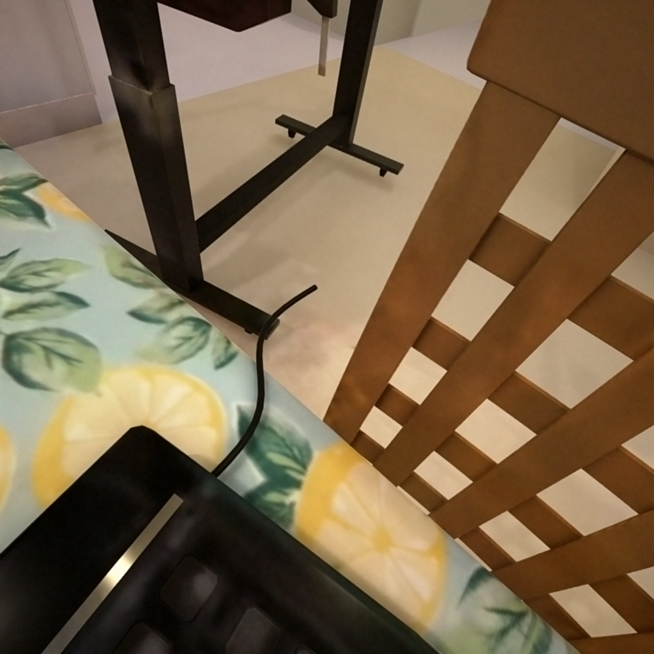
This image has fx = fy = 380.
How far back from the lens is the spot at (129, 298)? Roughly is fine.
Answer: Maybe 0.21 m.
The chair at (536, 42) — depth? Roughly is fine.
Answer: Its depth is about 0.14 m.
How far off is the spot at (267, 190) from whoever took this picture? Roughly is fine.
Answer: Approximately 1.22 m.
